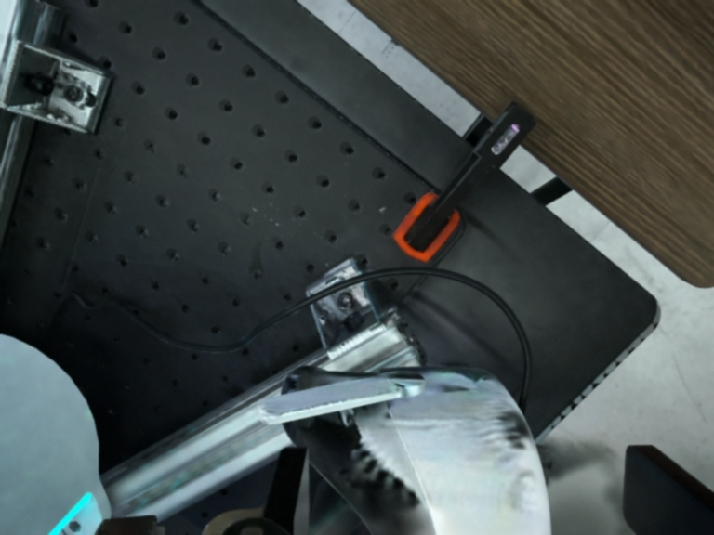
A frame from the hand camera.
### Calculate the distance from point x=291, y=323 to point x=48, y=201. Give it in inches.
7.1

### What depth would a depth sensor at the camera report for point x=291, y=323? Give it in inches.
14.8

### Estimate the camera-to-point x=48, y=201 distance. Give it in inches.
14.6

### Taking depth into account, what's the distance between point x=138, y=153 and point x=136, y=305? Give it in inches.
4.0

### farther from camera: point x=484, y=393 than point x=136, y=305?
no

